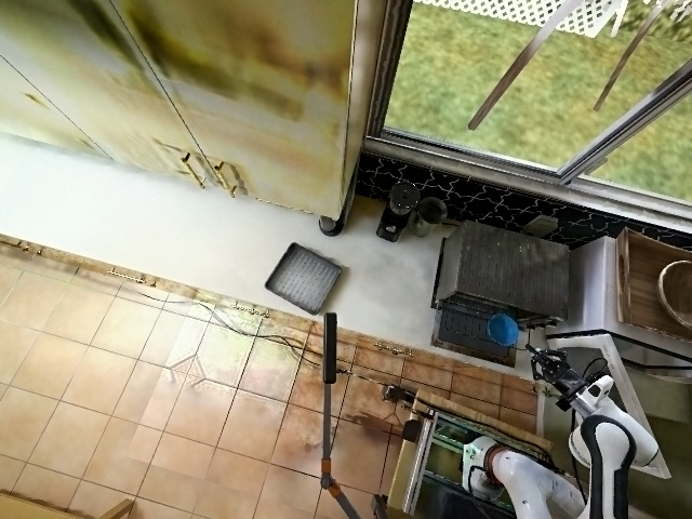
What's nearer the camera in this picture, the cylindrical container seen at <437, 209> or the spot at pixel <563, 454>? The cylindrical container seen at <437, 209>.
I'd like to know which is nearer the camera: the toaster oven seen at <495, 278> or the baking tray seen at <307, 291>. The toaster oven.
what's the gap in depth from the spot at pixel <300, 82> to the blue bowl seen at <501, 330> 64.6 cm.
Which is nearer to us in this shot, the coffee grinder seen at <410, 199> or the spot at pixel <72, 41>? The spot at pixel <72, 41>.
